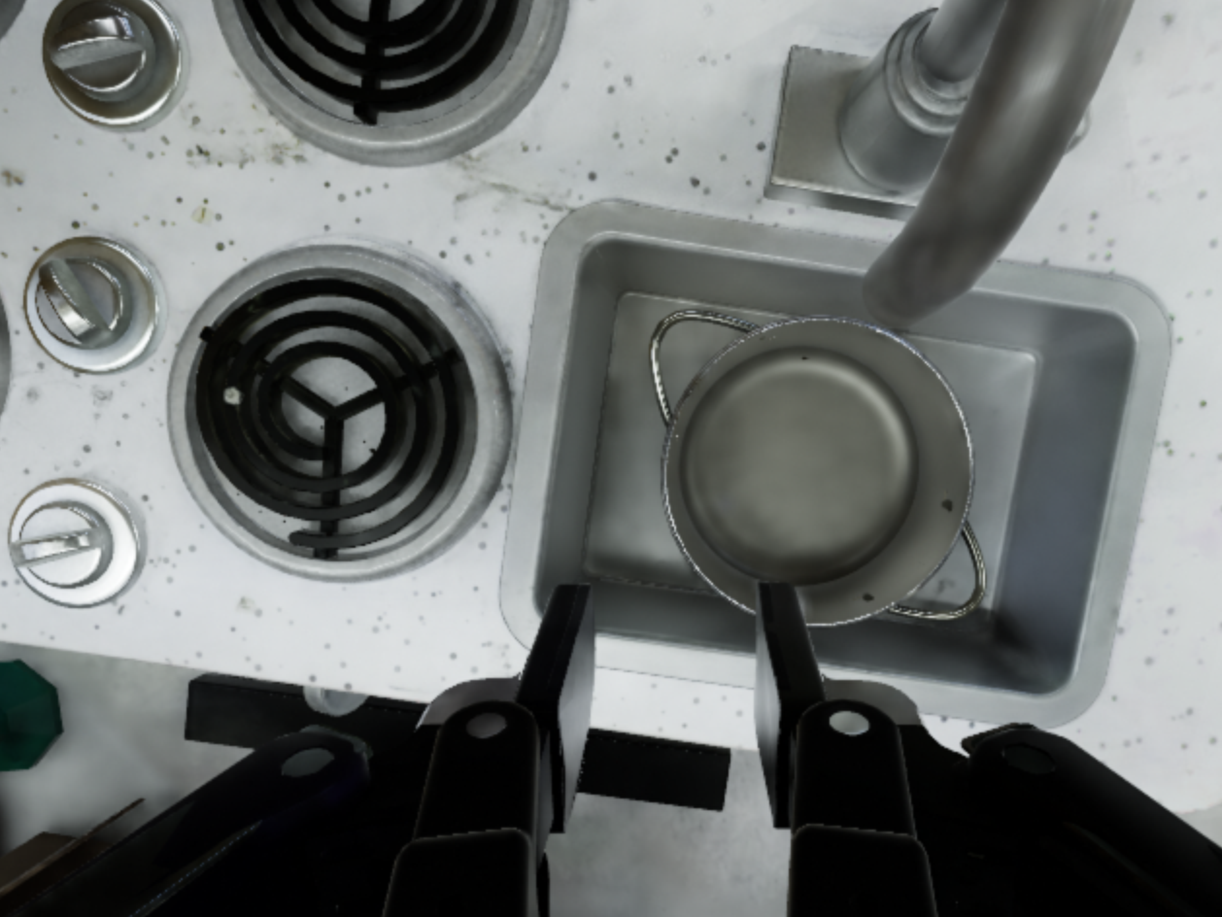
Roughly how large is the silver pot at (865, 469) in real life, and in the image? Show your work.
True size: about 13.2 cm
Opposite edges: (660, 474), (975, 455)
Size in the image = sqrt((975 - 660)^2 + (474 - 455)^2) = 316 px
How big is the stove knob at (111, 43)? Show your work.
True size: about 3.5 cm
Opposite edges: (72, 83), (138, 17)
Size in the image = sqrt((138 - 72)^2 + (83 - 17)^2) = 93 px
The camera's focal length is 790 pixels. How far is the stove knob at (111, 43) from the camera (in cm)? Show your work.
Depth = focal length * true size / size in the image = 790 * 3.5 / 93 = 29.7 cm
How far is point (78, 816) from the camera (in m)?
0.93
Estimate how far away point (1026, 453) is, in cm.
38.3
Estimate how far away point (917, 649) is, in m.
0.36
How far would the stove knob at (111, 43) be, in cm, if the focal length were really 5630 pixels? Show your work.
Depth = focal length * true size / size in the image = 5630 * 3.5 / 93 = 211.9 cm
